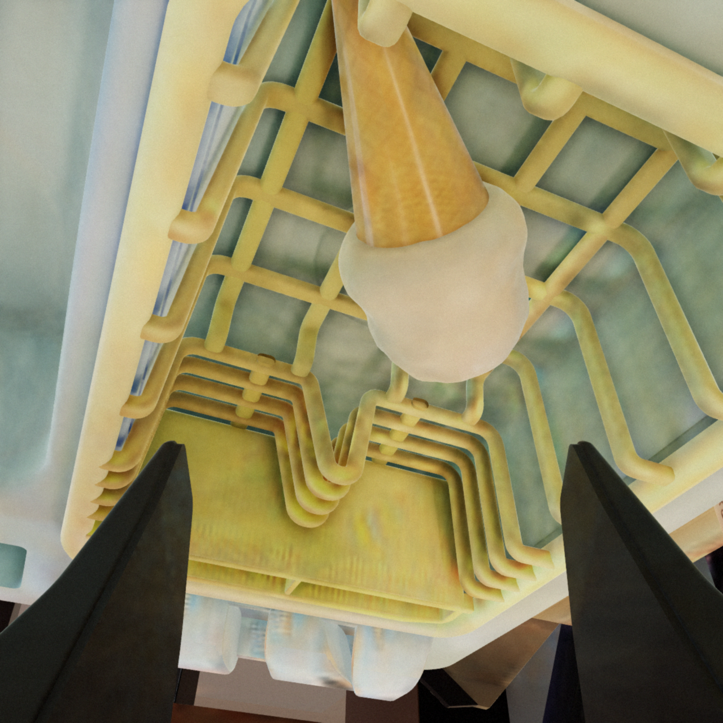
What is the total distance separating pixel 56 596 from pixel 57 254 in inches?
5.58

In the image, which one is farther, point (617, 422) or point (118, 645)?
point (617, 422)

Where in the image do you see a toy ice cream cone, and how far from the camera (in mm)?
[458,306], 137 mm

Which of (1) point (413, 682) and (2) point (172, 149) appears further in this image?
(1) point (413, 682)

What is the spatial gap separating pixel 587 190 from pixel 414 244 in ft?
0.20

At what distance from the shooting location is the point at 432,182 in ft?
0.43

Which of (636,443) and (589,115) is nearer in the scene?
(589,115)

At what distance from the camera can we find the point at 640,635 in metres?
0.07

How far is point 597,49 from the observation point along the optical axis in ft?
0.27

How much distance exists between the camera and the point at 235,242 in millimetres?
181

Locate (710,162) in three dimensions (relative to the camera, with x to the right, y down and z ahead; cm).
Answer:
(5.2, -3.0, 10.2)

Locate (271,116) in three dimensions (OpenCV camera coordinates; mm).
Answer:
(-20, -56, 155)

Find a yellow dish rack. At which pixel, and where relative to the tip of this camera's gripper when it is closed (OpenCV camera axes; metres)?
[262,490], offset (-0.032, 0.022, 0.104)

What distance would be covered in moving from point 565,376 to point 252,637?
13.6 cm

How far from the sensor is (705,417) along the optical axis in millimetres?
156

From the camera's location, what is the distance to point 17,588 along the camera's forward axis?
0.22 meters

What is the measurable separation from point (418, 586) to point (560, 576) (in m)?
0.04

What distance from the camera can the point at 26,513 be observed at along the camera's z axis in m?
0.18

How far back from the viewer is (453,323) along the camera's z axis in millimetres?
140
